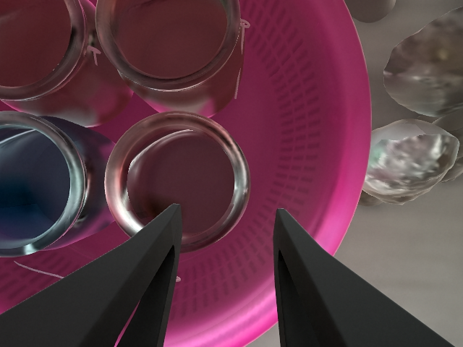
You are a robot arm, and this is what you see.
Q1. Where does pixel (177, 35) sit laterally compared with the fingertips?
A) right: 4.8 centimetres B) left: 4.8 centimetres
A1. B) left: 4.8 centimetres

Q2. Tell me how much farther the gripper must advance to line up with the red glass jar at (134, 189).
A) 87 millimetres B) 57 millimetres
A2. A) 87 millimetres

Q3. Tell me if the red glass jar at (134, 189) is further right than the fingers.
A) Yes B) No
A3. B) No

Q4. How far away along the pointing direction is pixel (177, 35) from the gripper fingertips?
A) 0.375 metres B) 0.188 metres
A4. B) 0.188 metres

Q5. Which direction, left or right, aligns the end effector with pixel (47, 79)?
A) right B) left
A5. B) left

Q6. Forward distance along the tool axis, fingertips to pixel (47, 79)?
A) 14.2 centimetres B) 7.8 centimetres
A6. B) 7.8 centimetres

